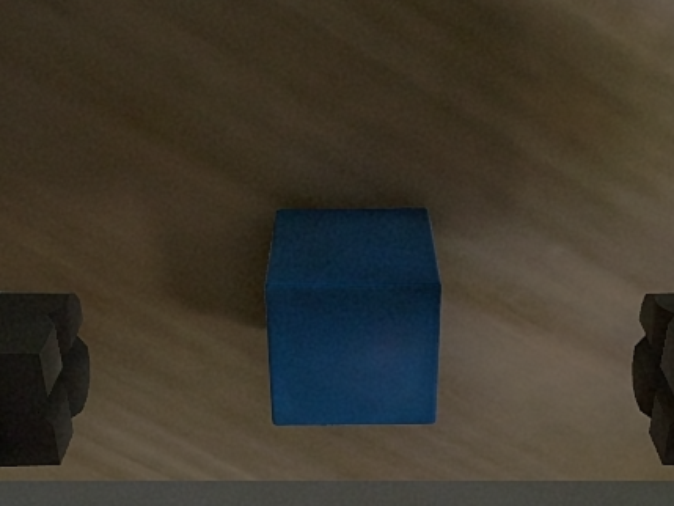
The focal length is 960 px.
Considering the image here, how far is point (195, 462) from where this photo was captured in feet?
0.617

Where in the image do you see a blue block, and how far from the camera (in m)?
[319,286], 0.139 m

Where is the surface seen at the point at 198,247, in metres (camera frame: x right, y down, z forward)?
(-0.024, -0.001, 0.165)

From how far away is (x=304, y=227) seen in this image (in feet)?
0.507

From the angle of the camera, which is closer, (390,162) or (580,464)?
(390,162)

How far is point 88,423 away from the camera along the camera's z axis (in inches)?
7.23

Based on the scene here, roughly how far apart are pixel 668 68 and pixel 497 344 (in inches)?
2.25

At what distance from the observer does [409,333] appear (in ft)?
0.467

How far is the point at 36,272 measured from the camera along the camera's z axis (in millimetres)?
168

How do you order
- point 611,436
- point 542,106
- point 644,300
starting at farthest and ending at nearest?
point 611,436 → point 542,106 → point 644,300

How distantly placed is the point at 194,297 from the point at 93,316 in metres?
0.019

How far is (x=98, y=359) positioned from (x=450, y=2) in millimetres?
89

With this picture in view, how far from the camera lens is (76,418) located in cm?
18.3

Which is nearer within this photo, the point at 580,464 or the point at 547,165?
the point at 547,165

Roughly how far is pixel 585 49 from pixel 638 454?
8.3 cm

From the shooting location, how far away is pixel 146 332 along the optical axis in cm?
17.4

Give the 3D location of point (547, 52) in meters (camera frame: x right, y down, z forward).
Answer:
(0.033, -0.031, 0.148)

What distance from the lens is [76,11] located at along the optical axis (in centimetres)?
14.6
